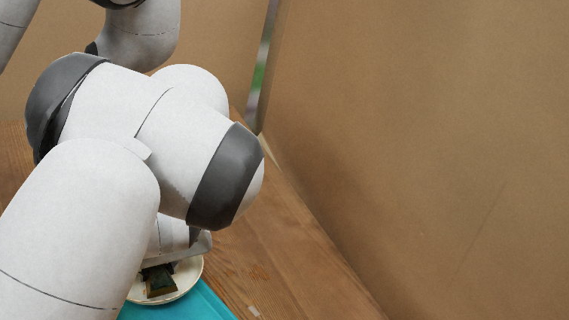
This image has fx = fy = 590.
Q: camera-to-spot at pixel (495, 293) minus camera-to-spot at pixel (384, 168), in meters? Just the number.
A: -0.220
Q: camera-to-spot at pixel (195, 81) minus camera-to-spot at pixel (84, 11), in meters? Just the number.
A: -0.752
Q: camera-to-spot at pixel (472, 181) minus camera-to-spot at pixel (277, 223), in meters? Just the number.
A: -0.380
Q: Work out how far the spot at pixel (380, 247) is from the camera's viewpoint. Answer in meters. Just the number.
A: 1.197
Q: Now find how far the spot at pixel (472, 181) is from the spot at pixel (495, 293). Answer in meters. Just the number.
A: 0.184
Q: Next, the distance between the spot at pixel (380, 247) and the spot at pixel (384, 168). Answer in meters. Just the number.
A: 0.166
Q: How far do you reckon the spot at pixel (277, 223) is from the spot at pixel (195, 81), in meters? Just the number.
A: 0.785
